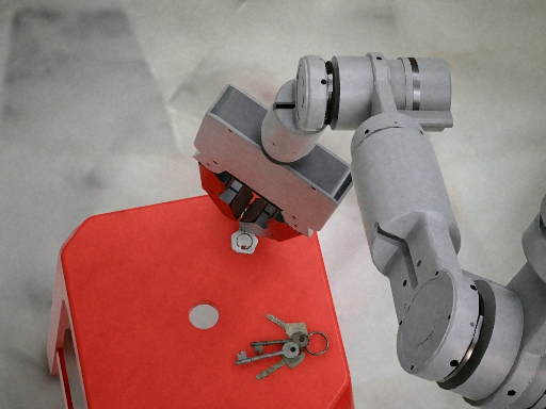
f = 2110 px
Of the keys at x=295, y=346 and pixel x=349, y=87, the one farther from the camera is the keys at x=295, y=346.
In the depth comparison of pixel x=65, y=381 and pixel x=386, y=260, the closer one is pixel x=386, y=260.
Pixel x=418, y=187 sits 1.67 m from the camera.
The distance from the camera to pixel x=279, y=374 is 2.22 m.
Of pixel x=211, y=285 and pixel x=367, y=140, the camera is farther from pixel x=211, y=285.
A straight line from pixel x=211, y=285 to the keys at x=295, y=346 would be 0.11 m long.
